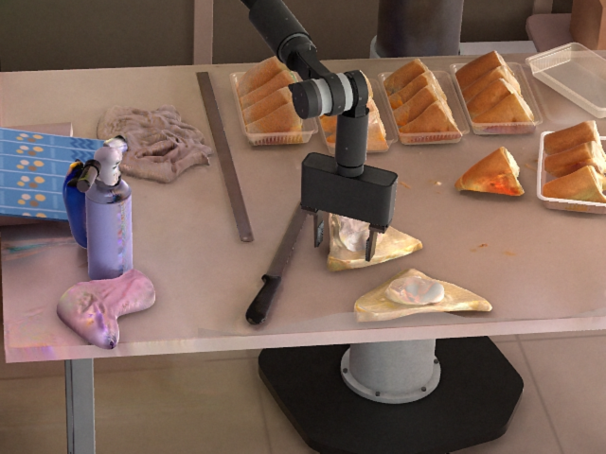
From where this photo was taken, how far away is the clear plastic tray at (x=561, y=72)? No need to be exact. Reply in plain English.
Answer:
Approximately 12 ft.
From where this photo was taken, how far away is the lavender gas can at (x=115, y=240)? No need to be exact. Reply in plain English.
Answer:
Approximately 10 ft.
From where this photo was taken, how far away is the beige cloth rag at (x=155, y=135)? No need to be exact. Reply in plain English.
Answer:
Approximately 11 ft.
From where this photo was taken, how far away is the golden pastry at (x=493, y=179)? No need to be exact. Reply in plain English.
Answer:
Approximately 11 ft.
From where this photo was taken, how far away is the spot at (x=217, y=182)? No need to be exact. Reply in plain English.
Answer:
Approximately 11 ft.
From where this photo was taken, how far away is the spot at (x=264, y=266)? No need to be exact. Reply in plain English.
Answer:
Approximately 10 ft.
